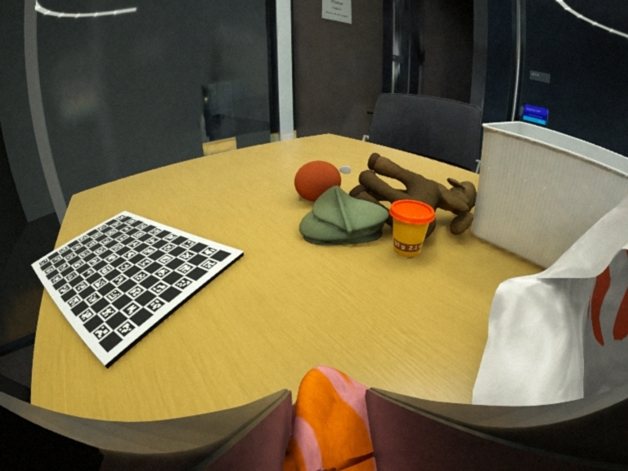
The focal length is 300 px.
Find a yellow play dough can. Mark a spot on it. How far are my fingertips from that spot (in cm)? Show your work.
Where the fingertips would meet: pixel (324, 399), depth: about 8.4 cm
Yellow play dough can: pixel (403, 235), depth: about 34.0 cm
Ahead = object depth - fingertip depth = 34.0 - 8.4 = 25.6 cm
Right of the fingertips: about 10.3 cm
Down from the fingertips: about -5.3 cm
Straight-line distance = sqrt(ahead^2 + right^2 + down^2) = sqrt(25.6^2 + 10.3^2 + (-5.3)^2) = 28.1 cm
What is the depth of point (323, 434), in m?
0.064
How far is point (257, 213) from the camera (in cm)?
47.4
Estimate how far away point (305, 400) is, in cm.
7.2
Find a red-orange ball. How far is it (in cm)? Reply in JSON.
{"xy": [312, 180], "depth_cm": 47.0}
